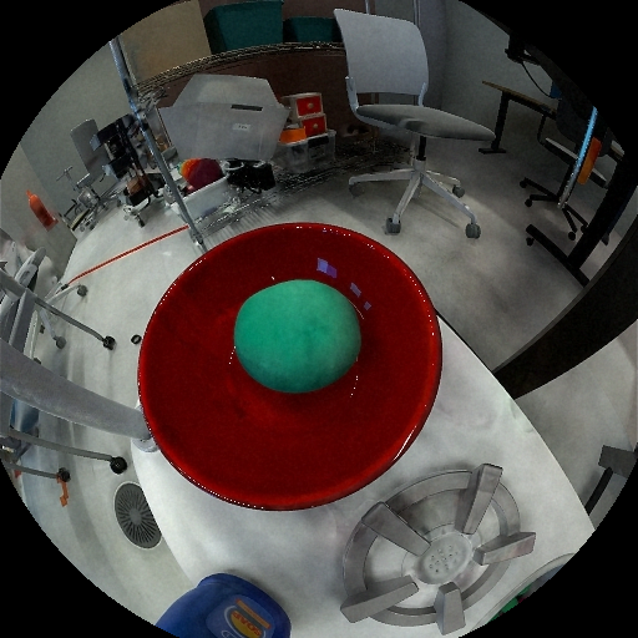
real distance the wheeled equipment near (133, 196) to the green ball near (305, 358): 68.7 inches
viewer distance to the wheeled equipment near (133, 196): 42.6 inches
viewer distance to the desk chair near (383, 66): 23.5 inches
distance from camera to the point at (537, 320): 24.4 inches
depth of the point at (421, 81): 25.8 inches
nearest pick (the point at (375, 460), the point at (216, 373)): The point at (375, 460)
